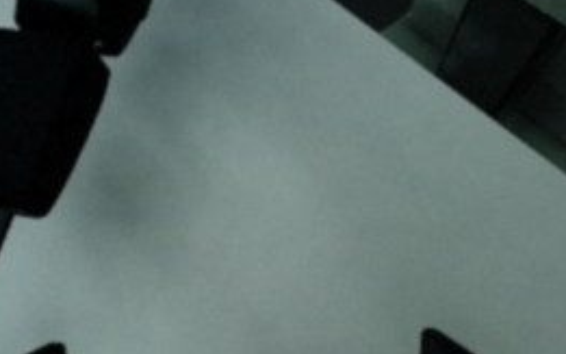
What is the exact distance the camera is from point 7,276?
0.24 meters

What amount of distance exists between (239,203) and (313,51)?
118 millimetres

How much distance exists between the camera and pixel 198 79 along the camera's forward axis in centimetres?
28.8

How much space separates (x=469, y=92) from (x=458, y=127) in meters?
0.47

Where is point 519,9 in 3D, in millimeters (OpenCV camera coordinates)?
(297, -211, 524)

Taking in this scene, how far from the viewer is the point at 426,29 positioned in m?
0.88

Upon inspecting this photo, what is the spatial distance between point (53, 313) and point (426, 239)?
0.19 metres

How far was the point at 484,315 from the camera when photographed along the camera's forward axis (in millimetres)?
224

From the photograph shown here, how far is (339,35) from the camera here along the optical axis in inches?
11.81

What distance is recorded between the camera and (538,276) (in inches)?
9.08

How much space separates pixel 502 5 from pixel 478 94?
0.17 m

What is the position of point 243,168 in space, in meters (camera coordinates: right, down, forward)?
(-0.021, -0.007, 0.260)

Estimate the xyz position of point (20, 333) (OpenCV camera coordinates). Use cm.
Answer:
(-12.6, 7.3, 22.8)

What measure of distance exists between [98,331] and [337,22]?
0.780ft

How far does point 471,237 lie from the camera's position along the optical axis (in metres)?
0.24

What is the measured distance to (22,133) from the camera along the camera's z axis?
17.1 cm

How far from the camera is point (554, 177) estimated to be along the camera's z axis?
0.25 meters
